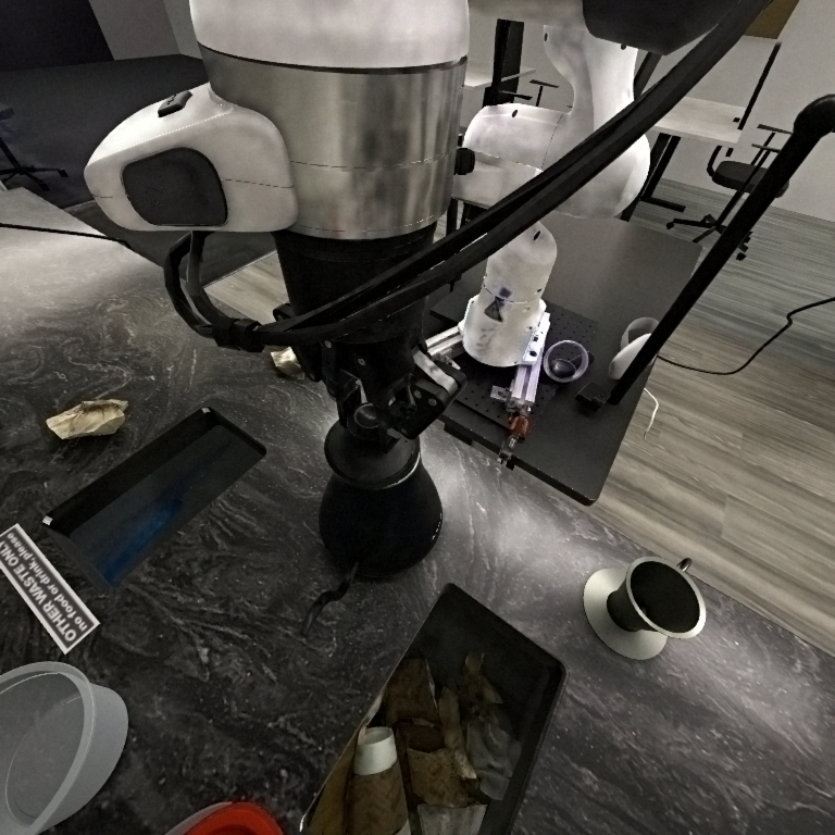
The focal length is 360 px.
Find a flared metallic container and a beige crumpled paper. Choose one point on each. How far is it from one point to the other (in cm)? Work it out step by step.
Flared metallic container: pixel (650, 594), depth ≈ 39.3 cm
Beige crumpled paper: pixel (73, 422), depth ≈ 47.3 cm
Gap in the image plane ≈ 72.6 cm
Depth gap = 47.3 − 39.3 = 8.0 cm
Straight-line distance = √(gap in the image plane² + depth gap²) = √(72.6² + 8.0²) = 73.0 cm
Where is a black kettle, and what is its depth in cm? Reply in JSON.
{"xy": [357, 516], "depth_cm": 35.2}
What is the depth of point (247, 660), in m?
0.362
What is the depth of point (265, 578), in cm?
41.0
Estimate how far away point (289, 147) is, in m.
0.110
